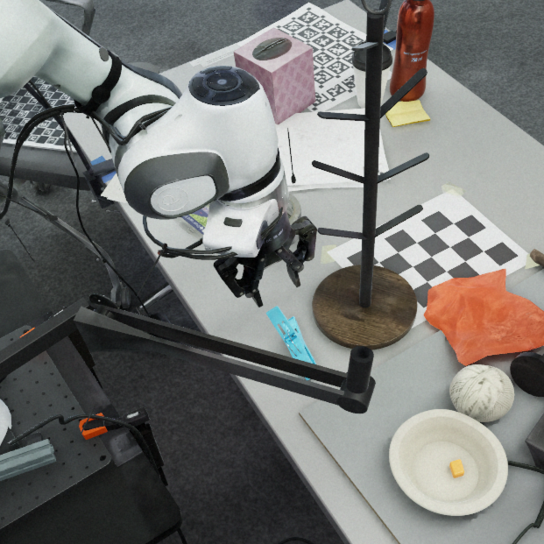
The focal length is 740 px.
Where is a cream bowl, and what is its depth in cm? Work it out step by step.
Pixel: (416, 463)
Edges: (393, 435), (502, 490)
Apparent span = √((502 − 393)² + (490 − 435)²) = 122 px
Real span ≈ 15.8 cm
Distance from the camera = focal length × real span / apparent span = 740 × 15.8 / 122 = 95.8 cm
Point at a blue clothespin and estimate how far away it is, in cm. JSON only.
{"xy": [300, 350], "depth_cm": 113.8}
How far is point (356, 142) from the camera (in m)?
1.464
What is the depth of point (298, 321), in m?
1.221
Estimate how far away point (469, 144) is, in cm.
144.5
